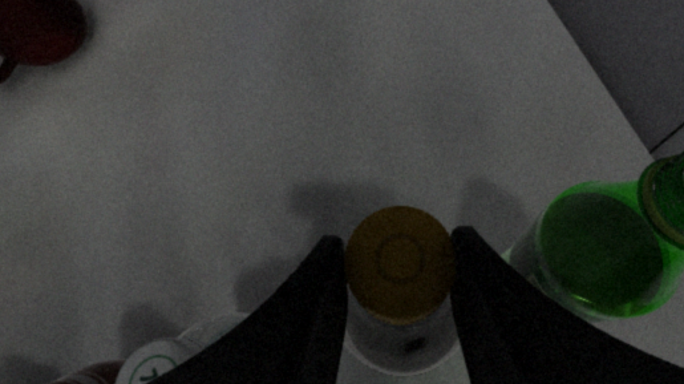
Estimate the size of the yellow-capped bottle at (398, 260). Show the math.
True span ≈ 3.0 cm
Edges: (369, 216), (432, 312)
Span in pixels = √((432 − 369)² + (312 − 216)²) = 115 px
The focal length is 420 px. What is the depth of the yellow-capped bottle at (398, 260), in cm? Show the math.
Distance from the camera = focal length × true span ÷ span in pixels = 420 × 3.0 ÷ 115 = 11.0 cm
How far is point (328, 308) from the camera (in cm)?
9.4
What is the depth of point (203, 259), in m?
0.35
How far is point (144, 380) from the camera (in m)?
0.16
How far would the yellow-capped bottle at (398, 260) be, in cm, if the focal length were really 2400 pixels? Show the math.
Distance from the camera = focal length × true span ÷ span in pixels = 2400 × 3.0 ÷ 115 = 62.6 cm
